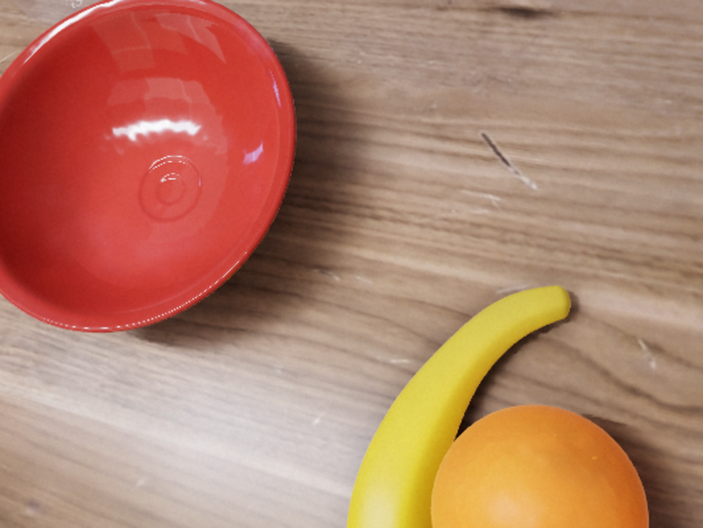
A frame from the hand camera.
- the banana located at (405, 441) distance from viewpoint: 312 mm
- the red dish located at (185, 145) distance from viewpoint: 399 mm
- point (426, 276) distance from viewpoint: 358 mm
- point (406, 60) distance from viewpoint: 390 mm
